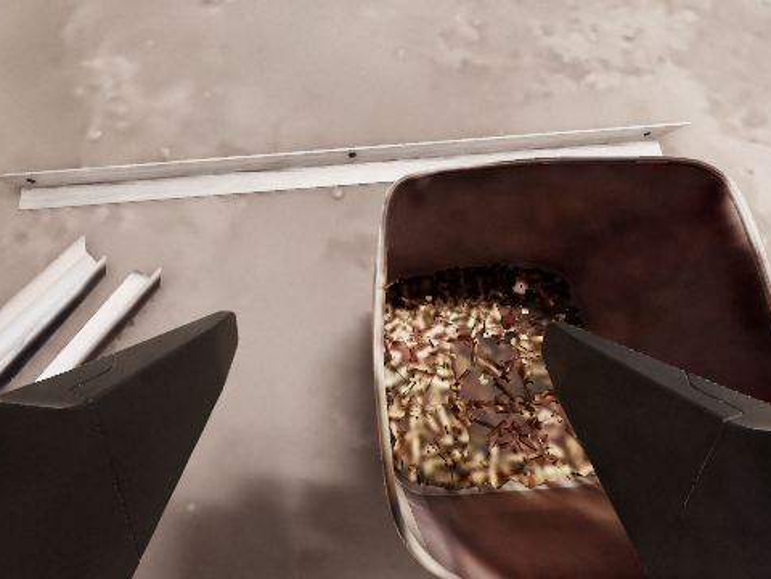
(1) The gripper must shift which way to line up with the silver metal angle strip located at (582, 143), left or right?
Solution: Going by the photo, right.
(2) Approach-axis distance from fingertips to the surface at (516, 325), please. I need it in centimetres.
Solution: Around 8.5 centimetres to go.
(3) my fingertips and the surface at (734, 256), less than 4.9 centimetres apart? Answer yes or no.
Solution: No
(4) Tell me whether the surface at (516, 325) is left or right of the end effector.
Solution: Right, I think.
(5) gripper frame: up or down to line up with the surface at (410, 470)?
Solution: In the tool frame, pointing straight at the surface at (410, 470) requires the gripper to move down.
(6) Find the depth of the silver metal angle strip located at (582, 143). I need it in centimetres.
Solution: Roughly 30.1 centimetres from the viewpoint.
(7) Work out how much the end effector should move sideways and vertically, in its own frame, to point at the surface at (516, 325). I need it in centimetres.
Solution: Move the gripper 7.0 centimetres to the right and 4.3 centimetres down.
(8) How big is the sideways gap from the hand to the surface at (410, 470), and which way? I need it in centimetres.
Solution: Around 1.2 centimetres to the right.
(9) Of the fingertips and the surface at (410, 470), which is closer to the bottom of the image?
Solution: The surface at (410, 470) is closer to the bottom edge than the fingertips.
